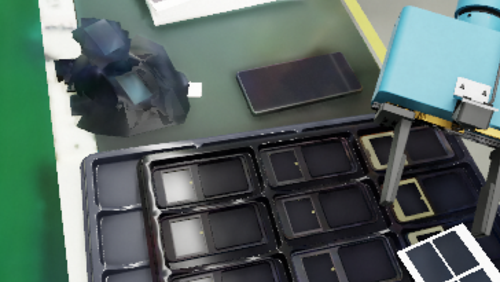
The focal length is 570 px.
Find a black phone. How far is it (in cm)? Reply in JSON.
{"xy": [302, 84], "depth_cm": 74.1}
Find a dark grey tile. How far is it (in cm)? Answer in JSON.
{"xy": [425, 264], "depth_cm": 55.9}
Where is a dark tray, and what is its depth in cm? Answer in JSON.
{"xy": [164, 271], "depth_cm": 53.6}
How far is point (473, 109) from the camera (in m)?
0.43
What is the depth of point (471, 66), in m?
0.47
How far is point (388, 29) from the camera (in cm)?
214.7
